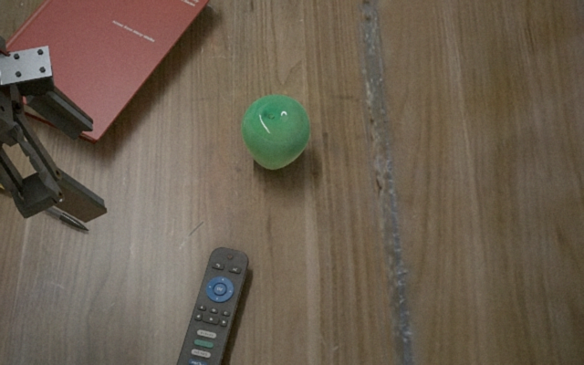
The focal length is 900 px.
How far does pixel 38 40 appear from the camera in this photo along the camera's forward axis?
976 mm

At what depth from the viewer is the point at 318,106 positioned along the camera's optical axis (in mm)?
988

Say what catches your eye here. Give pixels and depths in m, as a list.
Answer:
- mechanical pencil (56,213): 0.906 m
- tv remote (203,348): 0.828 m

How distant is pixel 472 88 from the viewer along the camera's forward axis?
100.6 cm

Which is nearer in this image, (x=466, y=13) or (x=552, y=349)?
(x=552, y=349)

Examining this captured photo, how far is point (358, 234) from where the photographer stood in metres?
0.911

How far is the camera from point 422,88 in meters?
1.004

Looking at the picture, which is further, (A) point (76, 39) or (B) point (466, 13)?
(B) point (466, 13)

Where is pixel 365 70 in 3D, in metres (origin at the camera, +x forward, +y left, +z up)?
(1.014, -0.083, 0.126)

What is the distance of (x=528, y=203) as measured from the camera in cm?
93.4

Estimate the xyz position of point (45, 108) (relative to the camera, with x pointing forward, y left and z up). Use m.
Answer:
(0.704, 0.192, 0.058)

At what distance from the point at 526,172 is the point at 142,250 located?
407 mm

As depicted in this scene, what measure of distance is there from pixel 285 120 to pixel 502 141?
24.7 cm

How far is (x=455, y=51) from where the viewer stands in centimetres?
103.1

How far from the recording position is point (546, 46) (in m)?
1.038

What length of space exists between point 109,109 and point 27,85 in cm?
32.8

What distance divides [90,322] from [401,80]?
427 mm

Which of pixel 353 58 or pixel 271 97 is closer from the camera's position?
pixel 271 97
